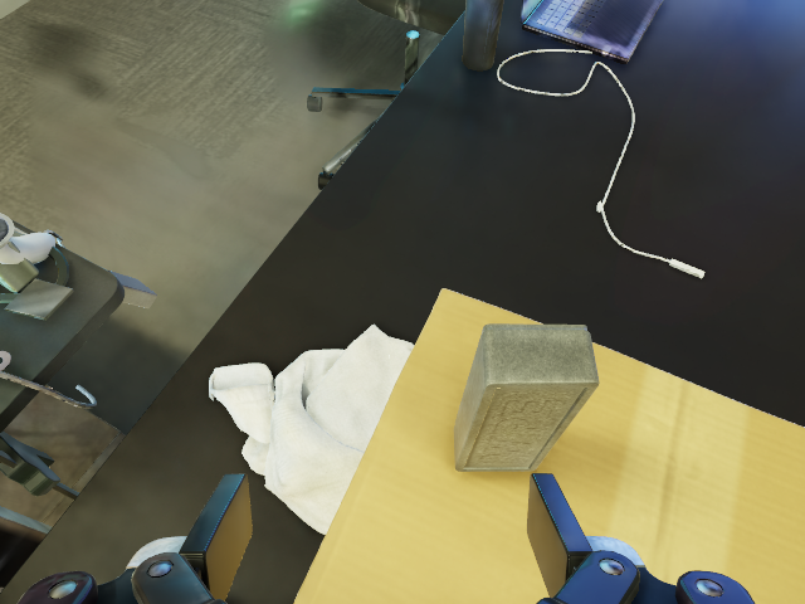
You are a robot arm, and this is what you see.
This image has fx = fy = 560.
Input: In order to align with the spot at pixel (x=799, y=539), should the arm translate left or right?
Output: Right
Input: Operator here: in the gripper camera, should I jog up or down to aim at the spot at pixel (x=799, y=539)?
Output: Down
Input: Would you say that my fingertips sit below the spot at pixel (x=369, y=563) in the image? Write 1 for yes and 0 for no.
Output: 0
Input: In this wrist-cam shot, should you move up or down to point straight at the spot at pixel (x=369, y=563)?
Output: Down
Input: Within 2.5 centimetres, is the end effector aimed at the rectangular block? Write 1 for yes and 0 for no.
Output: 0
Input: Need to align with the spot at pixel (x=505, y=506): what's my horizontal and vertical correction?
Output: Right by 6.5 centimetres, down by 10.2 centimetres
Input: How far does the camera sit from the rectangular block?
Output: 24.0 centimetres
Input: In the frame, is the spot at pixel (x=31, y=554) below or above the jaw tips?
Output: Below
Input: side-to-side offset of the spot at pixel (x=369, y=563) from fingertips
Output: Left by 1.5 centimetres
